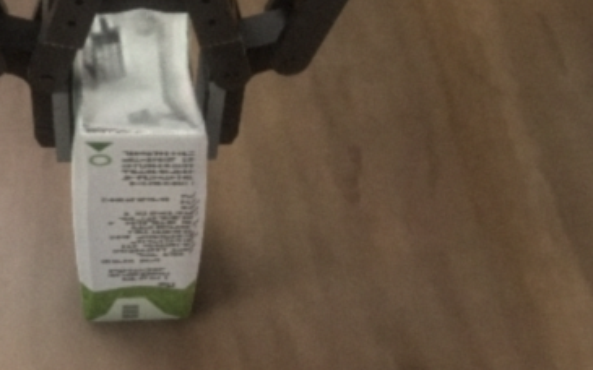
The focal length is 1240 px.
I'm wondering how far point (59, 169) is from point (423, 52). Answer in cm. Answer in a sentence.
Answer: Between point (423, 52) and point (59, 169), the distance is 17.6 cm.
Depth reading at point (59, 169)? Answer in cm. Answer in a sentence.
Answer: Point (59, 169) appears at a camera distance of 50.1 cm.
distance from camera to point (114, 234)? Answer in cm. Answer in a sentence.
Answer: The camera depth at point (114, 234) is 41.6 cm.
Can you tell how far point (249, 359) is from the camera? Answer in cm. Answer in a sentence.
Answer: Point (249, 359) has a depth from the camera of 45.7 cm.
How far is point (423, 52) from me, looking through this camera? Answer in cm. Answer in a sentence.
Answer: Point (423, 52) appears at a camera distance of 56.8 cm.
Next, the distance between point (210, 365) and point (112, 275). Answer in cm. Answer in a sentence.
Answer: The distance separating point (210, 365) and point (112, 275) is roughly 5.1 cm.
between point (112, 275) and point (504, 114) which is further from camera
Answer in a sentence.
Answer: Comparing point (504, 114) and point (112, 275), the more distant object is point (504, 114).
